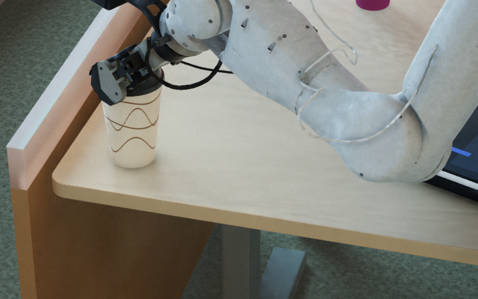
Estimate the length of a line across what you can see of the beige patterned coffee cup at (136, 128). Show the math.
True size ≈ 7.2 cm
Opposite edges: (107, 134), (157, 125)
Apparent size = √((157 − 107)² + (134 − 125)²) = 51 px
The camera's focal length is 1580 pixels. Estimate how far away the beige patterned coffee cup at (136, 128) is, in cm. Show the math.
Distance from the camera = focal length × true size ÷ apparent size = 1580 × 7.2 ÷ 51 = 223.1 cm
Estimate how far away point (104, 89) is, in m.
2.14
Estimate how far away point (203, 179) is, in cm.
223.1
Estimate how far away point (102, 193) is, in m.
2.21
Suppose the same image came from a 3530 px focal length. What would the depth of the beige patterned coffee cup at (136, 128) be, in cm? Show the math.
Distance from the camera = focal length × true size ÷ apparent size = 3530 × 7.2 ÷ 51 = 498.4 cm
